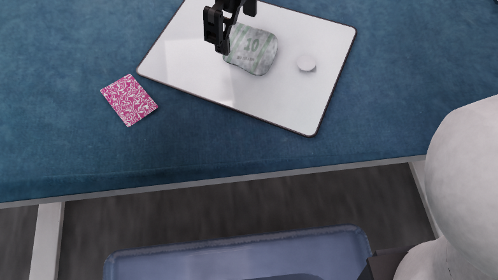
The physical width of the pink card comes out to 6 cm.
The picture puts the pink card at a depth of 73 cm.
